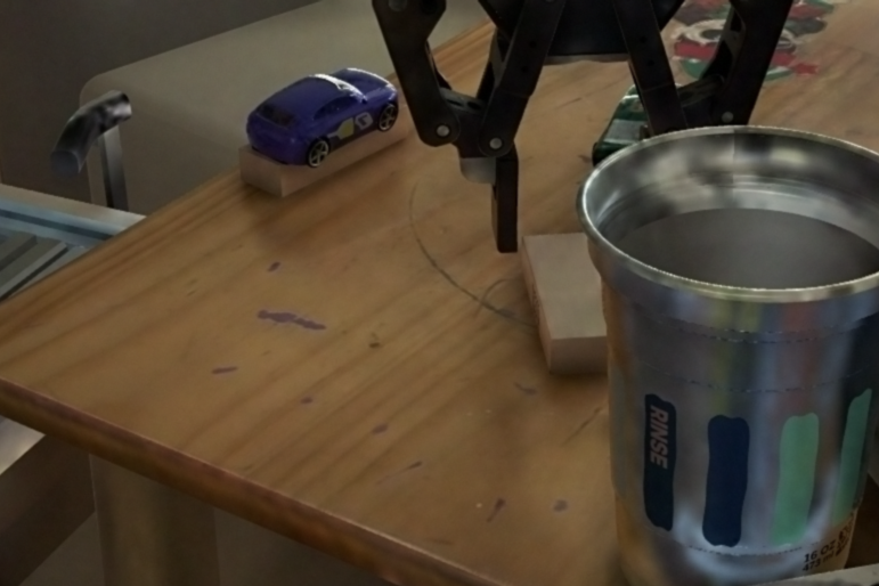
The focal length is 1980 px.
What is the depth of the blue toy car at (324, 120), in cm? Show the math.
Physical span ≈ 3.3 cm
Edge pixels: (303, 78), (339, 148)
Span in the image = √((339 - 303)² + (148 - 78)²) = 79 px
Depth = focal length × physical span / span in the image = 1980 × 3.3 / 79 = 82.7 cm
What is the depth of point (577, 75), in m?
0.906
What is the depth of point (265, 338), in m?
0.712
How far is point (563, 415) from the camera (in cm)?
66.9
